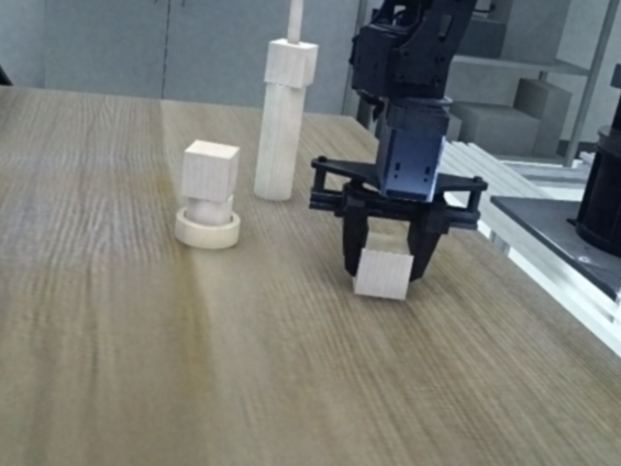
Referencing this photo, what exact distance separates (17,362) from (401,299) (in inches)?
8.66

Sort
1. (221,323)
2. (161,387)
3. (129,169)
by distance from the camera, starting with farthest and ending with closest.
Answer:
1. (129,169)
2. (221,323)
3. (161,387)

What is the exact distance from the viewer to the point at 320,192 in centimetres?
43.1

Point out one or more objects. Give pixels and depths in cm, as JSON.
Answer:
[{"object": "tall light wooden cylinder", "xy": [278, 159], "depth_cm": 56.6}, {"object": "light wooden cube", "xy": [388, 272], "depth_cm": 44.0}, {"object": "short light wooden cylinder", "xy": [207, 217], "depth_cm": 47.3}, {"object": "thin wooden rod", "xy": [296, 21], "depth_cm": 54.0}]

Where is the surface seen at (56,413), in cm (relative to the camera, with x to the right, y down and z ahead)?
(-10.4, 7.4, 30.2)

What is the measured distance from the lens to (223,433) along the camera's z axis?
30.7cm

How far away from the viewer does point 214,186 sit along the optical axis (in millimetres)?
463

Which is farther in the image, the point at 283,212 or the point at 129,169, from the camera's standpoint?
the point at 129,169

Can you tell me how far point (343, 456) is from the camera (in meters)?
0.305

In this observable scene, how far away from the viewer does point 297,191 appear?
0.608 meters

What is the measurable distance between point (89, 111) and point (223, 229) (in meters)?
0.342

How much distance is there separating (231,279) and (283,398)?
11.9 cm

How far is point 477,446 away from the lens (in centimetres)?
32.5

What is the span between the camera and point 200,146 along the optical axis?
0.471 m

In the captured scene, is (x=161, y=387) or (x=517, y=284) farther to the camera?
(x=517, y=284)

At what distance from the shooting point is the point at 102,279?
416mm

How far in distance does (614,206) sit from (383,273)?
0.207 metres

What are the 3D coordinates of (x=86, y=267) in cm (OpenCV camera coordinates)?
(-12.9, 2.0, 42.7)
